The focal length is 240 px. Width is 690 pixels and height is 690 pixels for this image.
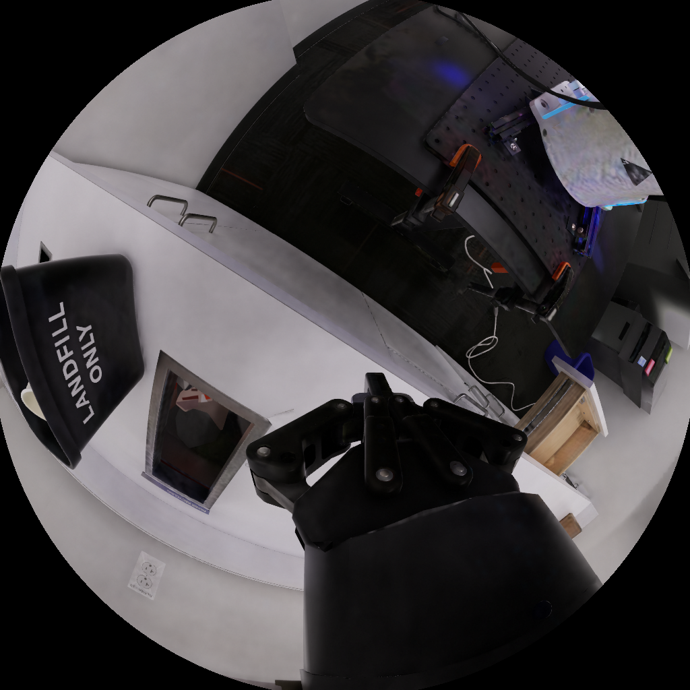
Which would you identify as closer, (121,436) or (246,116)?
(121,436)

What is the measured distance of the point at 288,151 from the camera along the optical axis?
0.80m

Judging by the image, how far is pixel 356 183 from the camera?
87.0 centimetres

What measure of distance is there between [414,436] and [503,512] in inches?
2.35

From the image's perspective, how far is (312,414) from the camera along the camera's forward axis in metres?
0.11

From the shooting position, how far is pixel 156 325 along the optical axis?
22.1 centimetres

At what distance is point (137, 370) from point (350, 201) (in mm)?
923

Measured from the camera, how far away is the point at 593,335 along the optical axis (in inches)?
34.81

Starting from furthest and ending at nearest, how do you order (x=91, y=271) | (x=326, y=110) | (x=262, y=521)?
1. (x=262, y=521)
2. (x=326, y=110)
3. (x=91, y=271)

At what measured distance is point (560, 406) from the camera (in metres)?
0.43

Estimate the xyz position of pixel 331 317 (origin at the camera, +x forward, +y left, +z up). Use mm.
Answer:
(376, 20, 42)

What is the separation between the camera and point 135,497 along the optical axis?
1.112ft

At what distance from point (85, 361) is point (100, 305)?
0.06 m

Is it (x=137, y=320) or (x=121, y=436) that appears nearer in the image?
(x=137, y=320)

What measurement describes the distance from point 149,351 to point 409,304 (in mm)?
1029

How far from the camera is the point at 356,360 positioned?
243mm

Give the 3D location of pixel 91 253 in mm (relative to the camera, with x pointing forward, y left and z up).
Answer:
(176, 334, 121)
